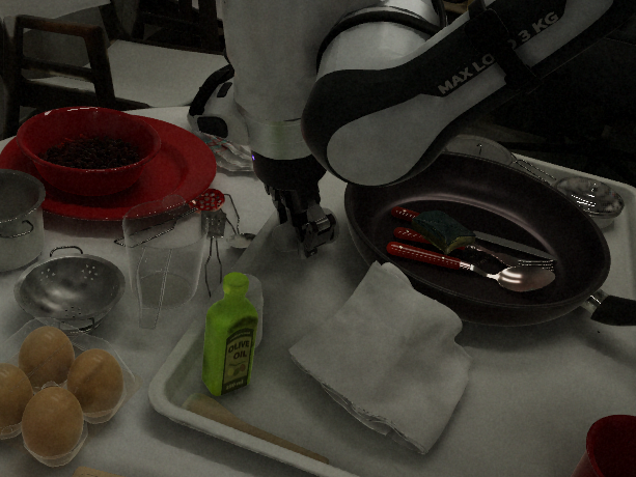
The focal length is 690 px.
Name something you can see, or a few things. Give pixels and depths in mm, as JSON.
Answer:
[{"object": "white towel", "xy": [382, 366], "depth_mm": 638}, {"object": "red bowl", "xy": [47, 124], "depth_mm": 858}, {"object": "clear cup", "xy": [163, 282], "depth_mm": 614}, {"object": "perforated metal bowl", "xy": [57, 298], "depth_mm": 674}]

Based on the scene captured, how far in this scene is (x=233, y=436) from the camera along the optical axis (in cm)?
55.4

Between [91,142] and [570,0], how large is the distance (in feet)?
2.116

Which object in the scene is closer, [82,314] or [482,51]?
[482,51]

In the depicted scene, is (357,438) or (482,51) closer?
(482,51)

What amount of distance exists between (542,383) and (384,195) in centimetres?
32.4

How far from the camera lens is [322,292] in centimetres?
74.7

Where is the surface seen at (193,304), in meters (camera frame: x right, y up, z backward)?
(-0.127, -0.067, -0.710)

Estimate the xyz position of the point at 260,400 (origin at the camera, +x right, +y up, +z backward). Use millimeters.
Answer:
(-51, -144, -615)

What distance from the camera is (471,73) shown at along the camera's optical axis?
0.432 m

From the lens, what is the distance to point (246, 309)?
0.572 meters

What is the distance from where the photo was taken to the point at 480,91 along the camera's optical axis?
0.444 metres

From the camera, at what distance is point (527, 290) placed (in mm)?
779

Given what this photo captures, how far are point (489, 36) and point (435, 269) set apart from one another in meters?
0.427

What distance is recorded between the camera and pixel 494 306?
686 mm

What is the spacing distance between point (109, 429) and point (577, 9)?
18.37 inches

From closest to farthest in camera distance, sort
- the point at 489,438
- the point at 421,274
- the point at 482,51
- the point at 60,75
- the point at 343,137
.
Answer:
1. the point at 482,51
2. the point at 343,137
3. the point at 489,438
4. the point at 421,274
5. the point at 60,75

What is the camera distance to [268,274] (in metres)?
0.759
